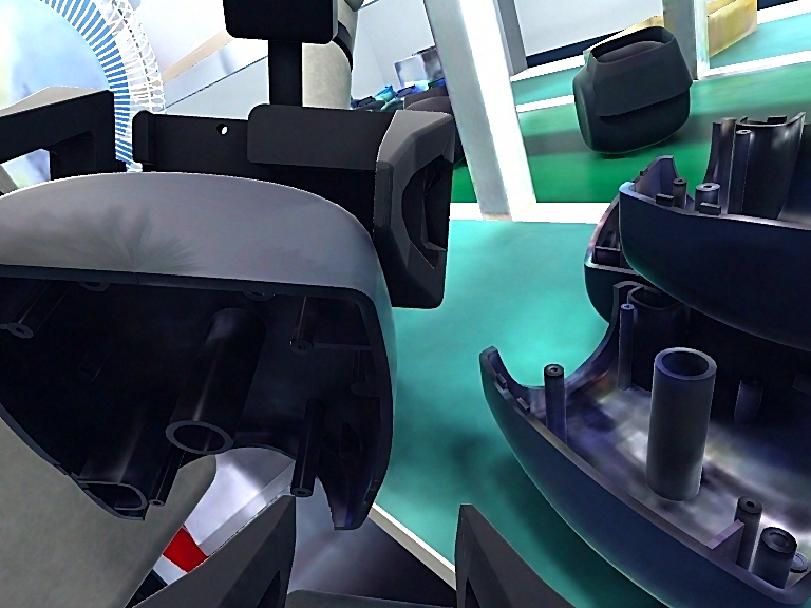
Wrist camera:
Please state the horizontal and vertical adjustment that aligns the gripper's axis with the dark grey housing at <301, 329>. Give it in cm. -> left: 1.7; up: 4.0
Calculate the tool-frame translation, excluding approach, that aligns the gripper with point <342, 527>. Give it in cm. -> left: 1.6; down: 5.3
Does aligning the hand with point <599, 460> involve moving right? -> Yep.
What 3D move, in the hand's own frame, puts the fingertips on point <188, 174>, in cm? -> left: 4.7; up: 7.2; forward: 3.8
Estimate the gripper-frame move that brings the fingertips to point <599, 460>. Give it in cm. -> right: 8.7; down: 4.5; forward: 8.4
